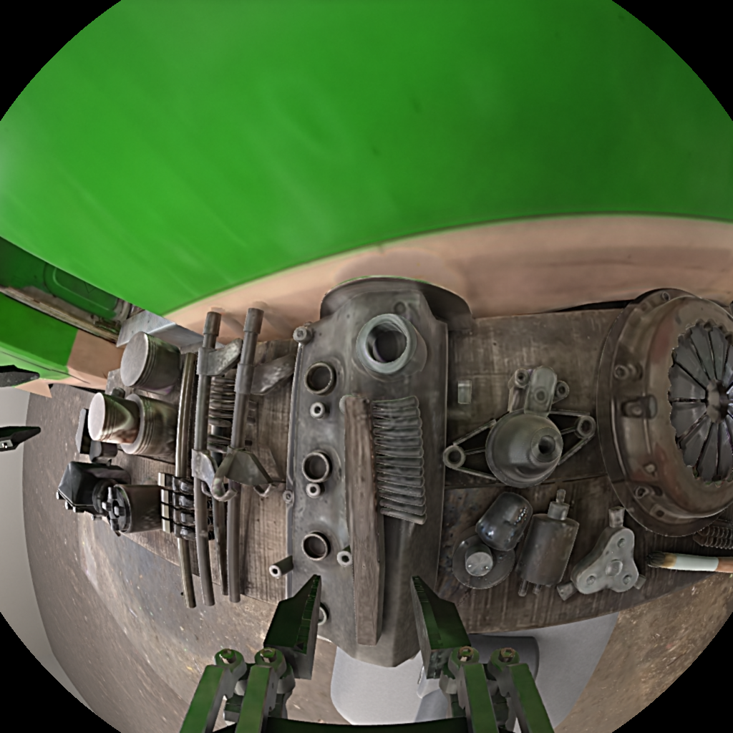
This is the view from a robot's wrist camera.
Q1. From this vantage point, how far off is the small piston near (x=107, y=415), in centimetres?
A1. about 24.7 cm

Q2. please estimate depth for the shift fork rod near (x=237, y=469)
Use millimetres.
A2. about 252 mm

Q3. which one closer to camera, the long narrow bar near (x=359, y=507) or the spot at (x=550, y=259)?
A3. the long narrow bar near (x=359, y=507)

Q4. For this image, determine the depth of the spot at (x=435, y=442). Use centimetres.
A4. about 22.0 cm

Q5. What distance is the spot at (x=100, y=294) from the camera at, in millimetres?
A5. about 611 mm

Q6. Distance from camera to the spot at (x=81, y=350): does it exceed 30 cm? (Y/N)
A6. Y

